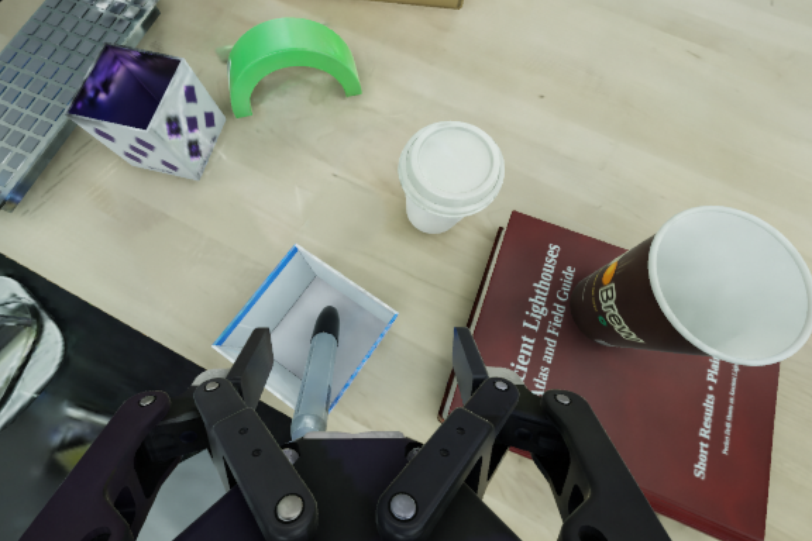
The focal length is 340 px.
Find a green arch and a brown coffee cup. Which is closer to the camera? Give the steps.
Green arch: at (258, 47), depth ≈ 32.3 cm
Brown coffee cup: at (695, 278), depth ≈ 24.4 cm
Compare the depths: 24.4 < 32.3
Closer to the camera: brown coffee cup
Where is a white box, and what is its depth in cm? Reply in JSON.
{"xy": [124, 106], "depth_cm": 34.2}
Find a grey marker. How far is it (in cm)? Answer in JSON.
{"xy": [316, 375], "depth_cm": 22.5}
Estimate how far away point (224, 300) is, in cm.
33.2
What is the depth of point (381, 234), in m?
0.348
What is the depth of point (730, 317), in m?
0.222
